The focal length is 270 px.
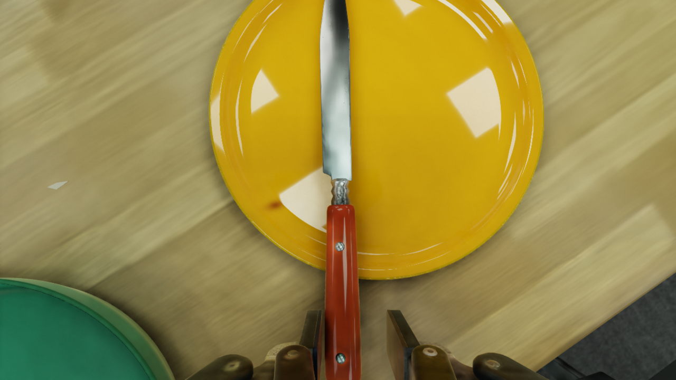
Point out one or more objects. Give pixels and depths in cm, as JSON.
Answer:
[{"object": "knife", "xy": [339, 240], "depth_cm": 13.2}]

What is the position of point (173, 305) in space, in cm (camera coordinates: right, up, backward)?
(-9.0, -6.3, -15.0)

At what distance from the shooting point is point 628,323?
0.888 m

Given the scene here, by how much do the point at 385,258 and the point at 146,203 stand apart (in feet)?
0.443

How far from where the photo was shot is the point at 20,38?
15.3 centimetres

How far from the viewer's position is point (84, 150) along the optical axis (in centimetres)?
15.1

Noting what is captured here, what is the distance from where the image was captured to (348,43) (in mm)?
148

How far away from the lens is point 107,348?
0.145m

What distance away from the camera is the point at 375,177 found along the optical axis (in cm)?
15.3

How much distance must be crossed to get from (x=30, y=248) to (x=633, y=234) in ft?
1.109

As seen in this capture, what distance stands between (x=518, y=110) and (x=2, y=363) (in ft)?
1.010

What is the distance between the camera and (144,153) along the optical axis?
0.152 metres

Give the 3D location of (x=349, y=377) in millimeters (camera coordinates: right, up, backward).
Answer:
(5, -84, -123)

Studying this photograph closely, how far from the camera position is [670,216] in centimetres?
16.0

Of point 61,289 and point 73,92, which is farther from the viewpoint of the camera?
point 73,92

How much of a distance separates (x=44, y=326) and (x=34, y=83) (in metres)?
0.132

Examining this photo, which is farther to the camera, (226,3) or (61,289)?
(226,3)

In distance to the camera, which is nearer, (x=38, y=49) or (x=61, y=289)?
(x=61, y=289)
